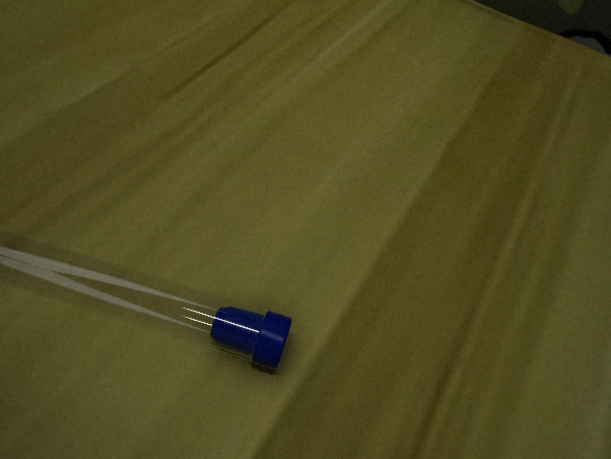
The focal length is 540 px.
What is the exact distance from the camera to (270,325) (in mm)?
156

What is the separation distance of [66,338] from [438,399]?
0.12 m

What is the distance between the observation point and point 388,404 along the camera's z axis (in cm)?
16.4

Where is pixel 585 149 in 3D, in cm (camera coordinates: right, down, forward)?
(14.0, -4.0, 26.8)

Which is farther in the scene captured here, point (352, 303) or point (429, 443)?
point (352, 303)

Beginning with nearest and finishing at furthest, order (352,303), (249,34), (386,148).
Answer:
(352,303) < (386,148) < (249,34)

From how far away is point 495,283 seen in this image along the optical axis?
202mm

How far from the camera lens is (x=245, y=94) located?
0.25m

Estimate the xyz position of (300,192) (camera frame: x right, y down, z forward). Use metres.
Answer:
(-0.002, -0.015, 0.215)

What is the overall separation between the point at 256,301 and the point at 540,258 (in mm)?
117

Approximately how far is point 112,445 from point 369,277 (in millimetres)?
98

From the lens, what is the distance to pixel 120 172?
8.06 inches

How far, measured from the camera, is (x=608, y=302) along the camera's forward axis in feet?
0.68

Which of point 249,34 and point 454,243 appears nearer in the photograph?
point 454,243

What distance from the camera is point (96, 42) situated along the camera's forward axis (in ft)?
0.83

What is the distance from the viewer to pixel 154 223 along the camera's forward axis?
0.630 feet

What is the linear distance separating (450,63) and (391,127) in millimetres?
75
